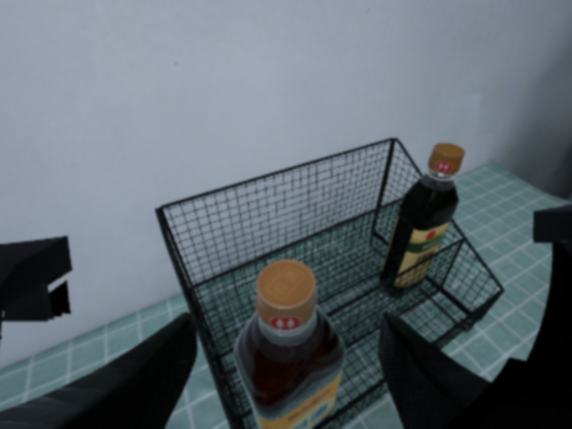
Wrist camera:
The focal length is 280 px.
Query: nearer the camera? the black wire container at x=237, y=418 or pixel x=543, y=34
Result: black wire container at x=237, y=418
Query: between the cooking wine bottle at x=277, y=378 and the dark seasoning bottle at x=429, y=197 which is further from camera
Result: dark seasoning bottle
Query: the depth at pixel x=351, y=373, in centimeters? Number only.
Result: 38.8
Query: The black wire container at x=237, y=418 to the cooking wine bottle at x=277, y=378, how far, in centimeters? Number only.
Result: 20.5
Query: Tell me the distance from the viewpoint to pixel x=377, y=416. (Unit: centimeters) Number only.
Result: 34.9
